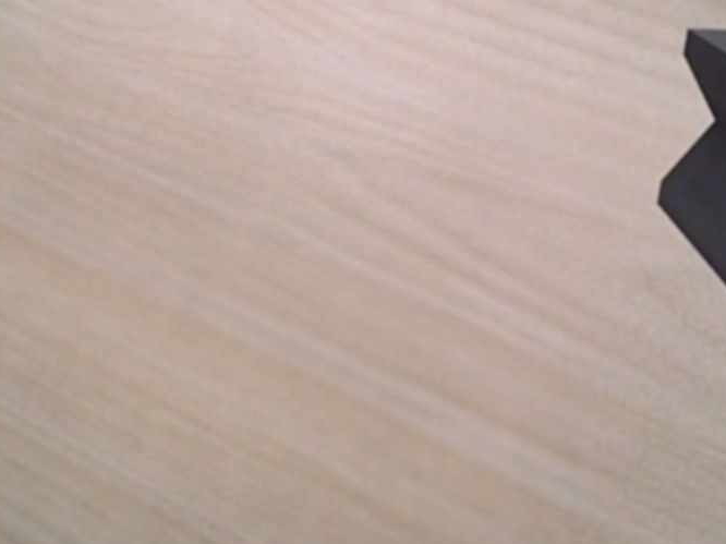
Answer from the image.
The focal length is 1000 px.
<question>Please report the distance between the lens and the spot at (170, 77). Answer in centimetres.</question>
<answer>31 cm</answer>
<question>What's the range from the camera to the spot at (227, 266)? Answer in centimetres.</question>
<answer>30 cm</answer>
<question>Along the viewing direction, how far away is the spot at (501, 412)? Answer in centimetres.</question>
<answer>27 cm</answer>
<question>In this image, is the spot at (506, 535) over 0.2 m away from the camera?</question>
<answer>yes</answer>
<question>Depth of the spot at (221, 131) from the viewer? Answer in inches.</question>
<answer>12 in</answer>
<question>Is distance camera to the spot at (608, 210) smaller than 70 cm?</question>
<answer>yes</answer>
